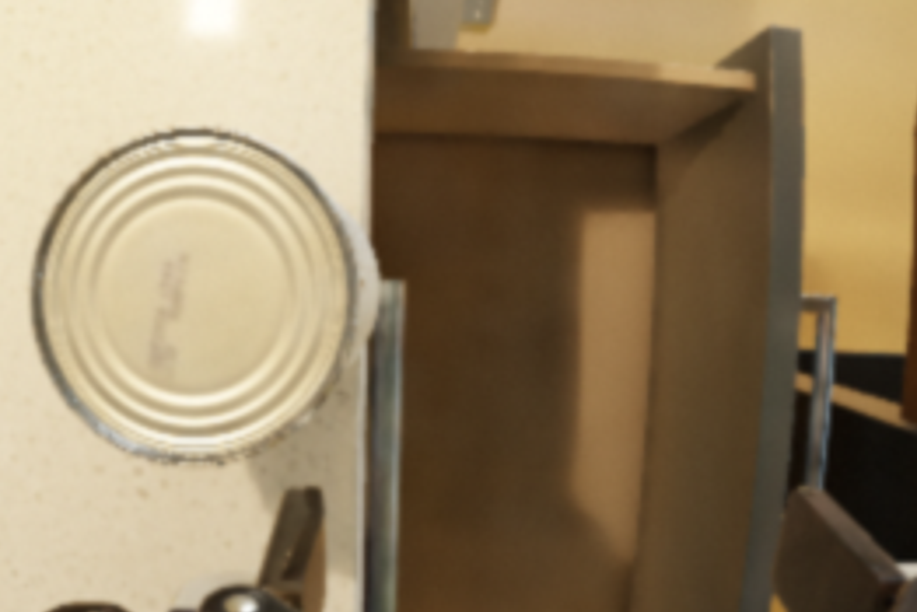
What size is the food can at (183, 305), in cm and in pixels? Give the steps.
Real span: about 7.6 cm
Edge pixels: (74, 415), (310, 178)
Span in pixels = sqrt((310 - 74)^2 + (415 - 178)^2) = 334 px
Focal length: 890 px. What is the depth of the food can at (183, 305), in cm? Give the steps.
Distance = focal length * real span / span in pixels = 890 * 7.6 / 334 = 20.3 cm
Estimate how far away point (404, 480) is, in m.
0.809
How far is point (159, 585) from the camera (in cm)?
31.5
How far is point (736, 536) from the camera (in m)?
0.542
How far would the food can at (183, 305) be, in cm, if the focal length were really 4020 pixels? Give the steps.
Distance = focal length * real span / span in pixels = 4020 * 7.6 / 334 = 91.5 cm
